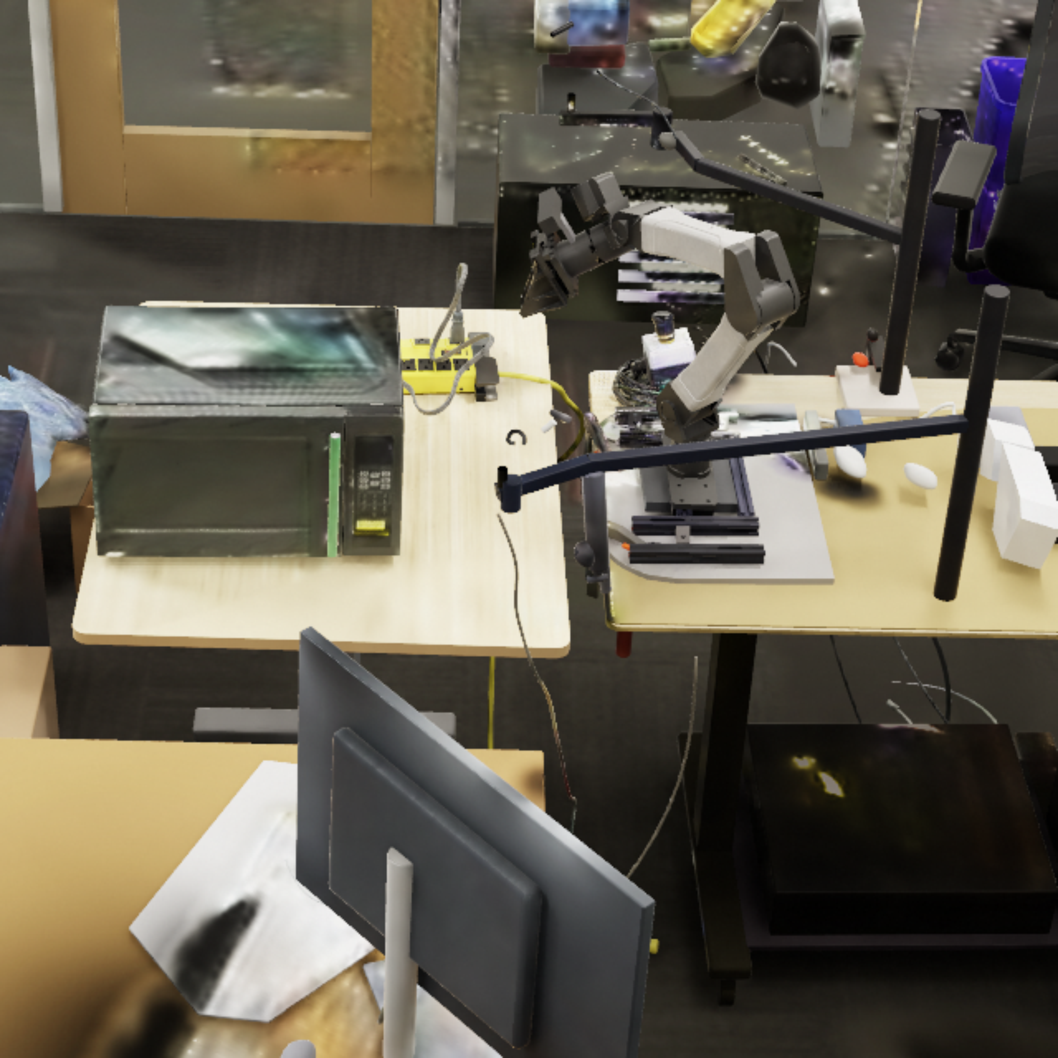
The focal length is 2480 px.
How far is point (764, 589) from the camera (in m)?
3.610
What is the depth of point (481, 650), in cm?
345.7
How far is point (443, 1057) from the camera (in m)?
2.954
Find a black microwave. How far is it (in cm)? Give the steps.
Location: (199, 422)
Endpoints: (89, 431), (405, 431)
Size in pixels = 405 − 89 = 316 px
Real size ≈ 43.6 cm
Distance = focal length × real size / size in pixels = 2480 × 43.6 / 316 = 342.2 cm
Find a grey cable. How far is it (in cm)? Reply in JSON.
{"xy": [460, 278], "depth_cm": 393.0}
